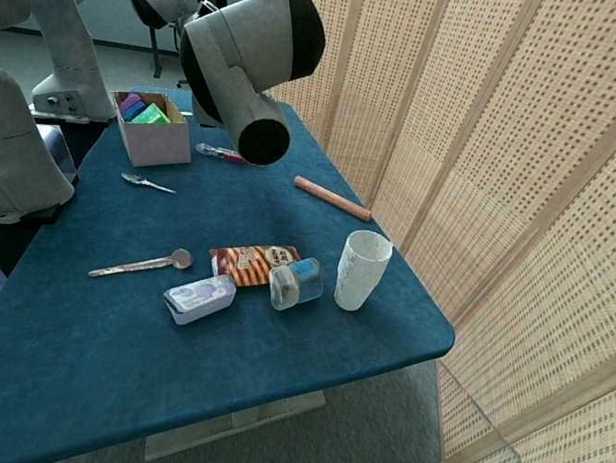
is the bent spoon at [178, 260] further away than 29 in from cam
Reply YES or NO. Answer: NO
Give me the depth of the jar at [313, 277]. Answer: 18.5 in
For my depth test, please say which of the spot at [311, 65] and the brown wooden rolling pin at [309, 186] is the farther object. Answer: the brown wooden rolling pin at [309, 186]
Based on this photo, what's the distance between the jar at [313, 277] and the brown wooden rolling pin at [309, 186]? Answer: 15.6 in
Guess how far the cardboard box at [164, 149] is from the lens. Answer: 30.7 in
